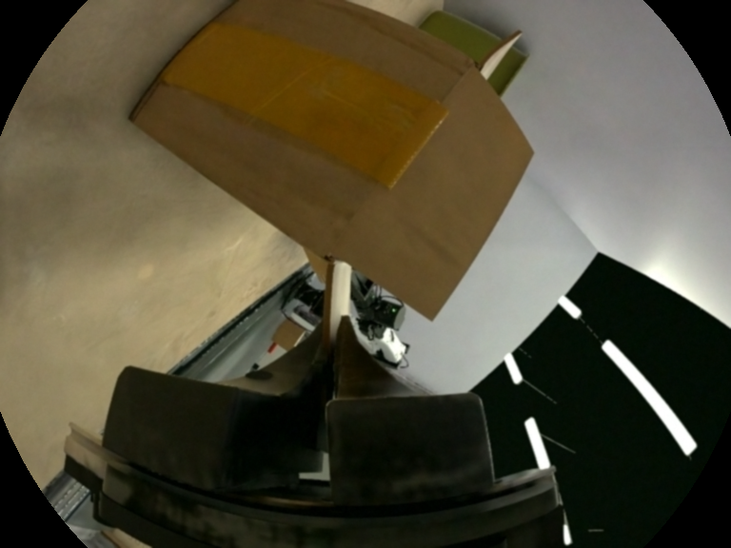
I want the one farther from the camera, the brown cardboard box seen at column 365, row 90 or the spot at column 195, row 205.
The spot at column 195, row 205.

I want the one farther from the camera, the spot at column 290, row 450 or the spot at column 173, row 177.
The spot at column 173, row 177.

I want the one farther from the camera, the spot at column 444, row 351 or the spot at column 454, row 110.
The spot at column 444, row 351.

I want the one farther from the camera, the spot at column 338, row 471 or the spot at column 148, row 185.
The spot at column 148, row 185.

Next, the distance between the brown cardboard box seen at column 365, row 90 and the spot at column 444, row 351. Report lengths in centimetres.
Roughly 122.0 centimetres.

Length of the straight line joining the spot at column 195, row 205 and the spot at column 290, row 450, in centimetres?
Roughly 21.9 centimetres.

